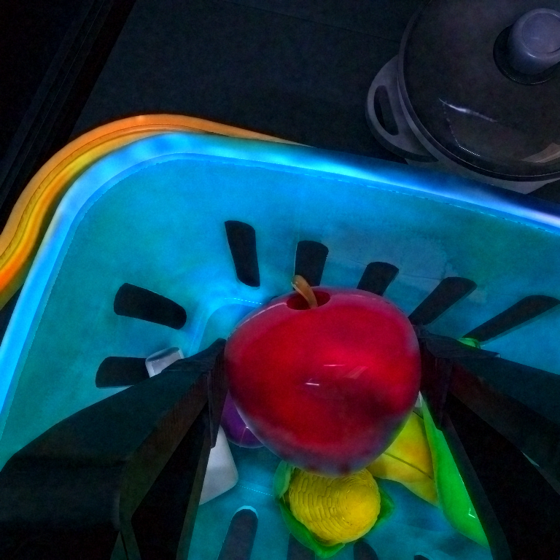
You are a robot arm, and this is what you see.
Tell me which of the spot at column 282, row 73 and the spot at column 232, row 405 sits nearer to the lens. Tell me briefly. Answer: It's the spot at column 232, row 405.
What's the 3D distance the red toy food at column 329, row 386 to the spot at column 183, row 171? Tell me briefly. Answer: Best guess: 0.096 meters.
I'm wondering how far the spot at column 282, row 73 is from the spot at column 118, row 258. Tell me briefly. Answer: Roughly 0.183 meters in a straight line.
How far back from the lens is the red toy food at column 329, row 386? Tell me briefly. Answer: I'd say 0.111 meters.
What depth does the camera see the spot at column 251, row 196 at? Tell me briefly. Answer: The spot at column 251, row 196 sits about 0.176 meters away.
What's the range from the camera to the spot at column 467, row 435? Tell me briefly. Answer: About 0.119 meters.
